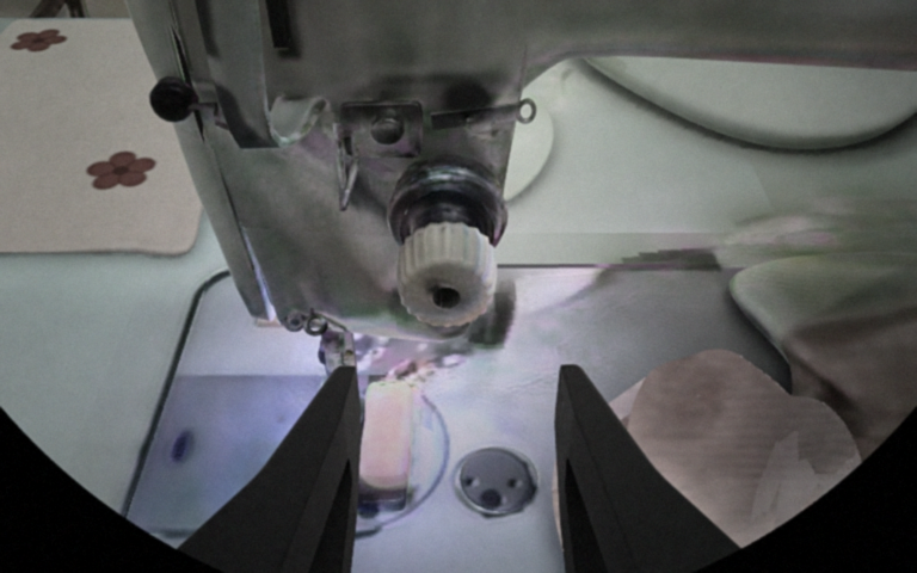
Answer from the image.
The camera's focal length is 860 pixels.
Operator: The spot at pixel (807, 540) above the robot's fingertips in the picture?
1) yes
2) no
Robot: 2
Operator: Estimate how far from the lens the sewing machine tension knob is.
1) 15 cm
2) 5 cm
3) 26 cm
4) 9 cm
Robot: 1
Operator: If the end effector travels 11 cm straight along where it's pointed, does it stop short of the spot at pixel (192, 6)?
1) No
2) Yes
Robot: 1
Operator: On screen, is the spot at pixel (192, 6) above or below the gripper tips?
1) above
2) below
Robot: 1
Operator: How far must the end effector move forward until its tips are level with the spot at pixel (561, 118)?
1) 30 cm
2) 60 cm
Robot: 1
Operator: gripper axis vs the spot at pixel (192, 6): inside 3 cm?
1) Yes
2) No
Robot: 2
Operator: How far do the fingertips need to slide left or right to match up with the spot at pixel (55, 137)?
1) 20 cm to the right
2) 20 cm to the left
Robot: 2
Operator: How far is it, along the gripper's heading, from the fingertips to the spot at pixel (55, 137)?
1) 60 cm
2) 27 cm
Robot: 2
